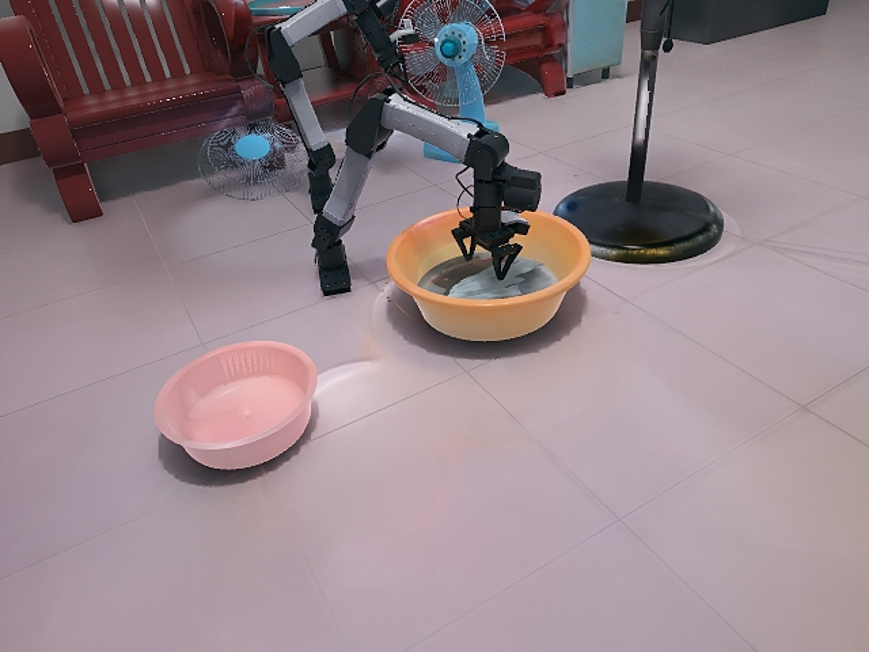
the pink plastic basin at (246, 391) real width: 0.8 feet
